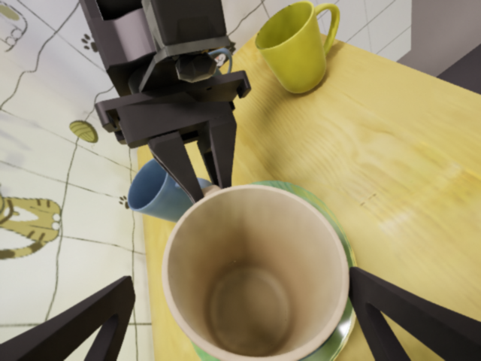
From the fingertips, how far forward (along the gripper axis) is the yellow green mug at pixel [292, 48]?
25.4 centimetres forward.
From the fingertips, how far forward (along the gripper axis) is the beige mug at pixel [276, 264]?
6.8 centimetres forward.
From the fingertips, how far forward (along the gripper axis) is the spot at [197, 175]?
33.6 centimetres forward.
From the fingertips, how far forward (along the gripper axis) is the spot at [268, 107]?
34.6 centimetres forward.
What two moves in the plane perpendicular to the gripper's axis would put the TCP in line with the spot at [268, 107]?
6.2 centimetres right and 7.2 centimetres up.
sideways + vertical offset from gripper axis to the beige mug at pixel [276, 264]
3.1 centimetres right and 4.7 centimetres down.
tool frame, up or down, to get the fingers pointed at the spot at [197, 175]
Down.
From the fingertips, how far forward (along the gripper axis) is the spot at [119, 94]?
10.5 centimetres forward.
